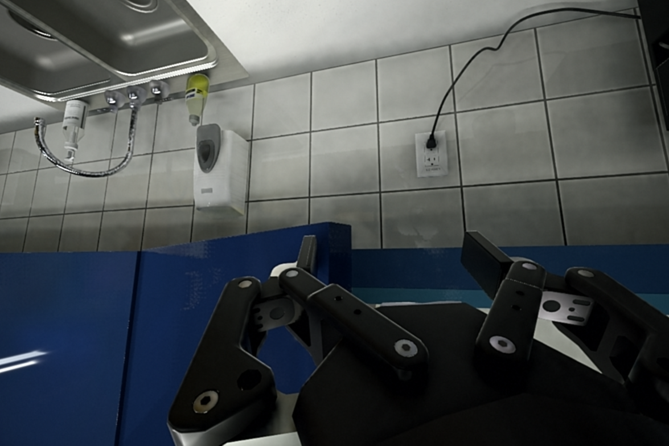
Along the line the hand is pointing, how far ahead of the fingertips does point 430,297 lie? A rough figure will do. 0.12 meters
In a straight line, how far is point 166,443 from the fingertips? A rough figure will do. 0.32 meters
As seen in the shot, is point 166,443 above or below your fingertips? Below
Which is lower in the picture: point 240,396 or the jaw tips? Point 240,396
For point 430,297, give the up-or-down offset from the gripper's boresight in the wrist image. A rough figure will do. Down 0.14 meters
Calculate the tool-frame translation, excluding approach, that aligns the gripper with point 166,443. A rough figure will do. Left 0.21 meters and down 0.24 meters
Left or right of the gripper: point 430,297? Right
